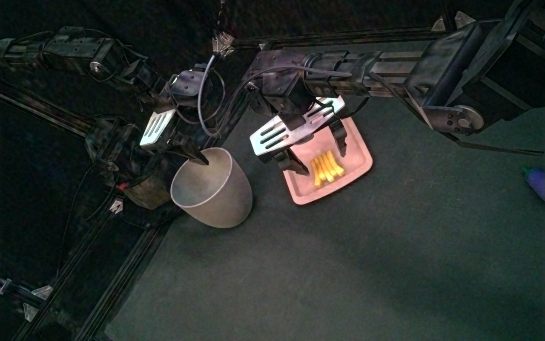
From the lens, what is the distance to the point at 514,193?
62.4cm

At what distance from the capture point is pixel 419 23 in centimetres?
90.4

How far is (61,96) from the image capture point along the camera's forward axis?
1041mm

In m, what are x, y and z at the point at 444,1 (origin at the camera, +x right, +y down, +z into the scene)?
(0.292, -0.288, 0.799)

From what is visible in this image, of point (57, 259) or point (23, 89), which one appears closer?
point (23, 89)

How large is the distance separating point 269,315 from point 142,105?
25.37 inches

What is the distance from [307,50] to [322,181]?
0.381m

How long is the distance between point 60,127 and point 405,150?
24.12 inches

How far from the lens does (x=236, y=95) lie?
1.790ft

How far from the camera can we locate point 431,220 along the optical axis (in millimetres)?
660

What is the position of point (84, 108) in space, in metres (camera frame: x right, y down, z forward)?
(-0.430, -0.141, 1.072)

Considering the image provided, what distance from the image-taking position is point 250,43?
3.776 ft

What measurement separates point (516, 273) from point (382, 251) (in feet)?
0.565

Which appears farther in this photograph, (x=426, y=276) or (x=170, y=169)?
(x=170, y=169)

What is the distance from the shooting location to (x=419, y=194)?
2.275 feet

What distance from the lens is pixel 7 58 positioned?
2.378ft

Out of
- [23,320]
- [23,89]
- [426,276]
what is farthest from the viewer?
[23,320]

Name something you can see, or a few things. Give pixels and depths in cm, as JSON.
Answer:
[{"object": "grey container", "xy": [225, 199], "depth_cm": 75.9}, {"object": "yellow fries", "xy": [320, 169], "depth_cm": 79.7}]
